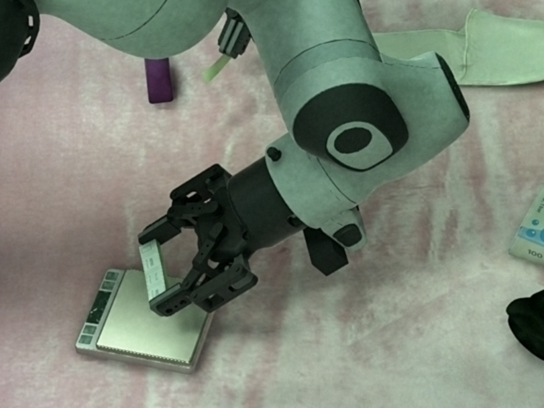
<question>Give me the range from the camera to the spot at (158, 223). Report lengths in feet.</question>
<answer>4.9</answer>
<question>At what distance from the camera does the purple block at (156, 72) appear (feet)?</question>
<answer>5.6</answer>
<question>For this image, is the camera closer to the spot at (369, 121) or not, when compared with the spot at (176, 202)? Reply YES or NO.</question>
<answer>YES</answer>
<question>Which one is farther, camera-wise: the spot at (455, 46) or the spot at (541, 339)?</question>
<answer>spot at (455, 46)</answer>
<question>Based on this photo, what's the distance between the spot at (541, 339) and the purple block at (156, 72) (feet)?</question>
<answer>1.7</answer>
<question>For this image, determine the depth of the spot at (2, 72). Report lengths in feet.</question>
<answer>3.4</answer>
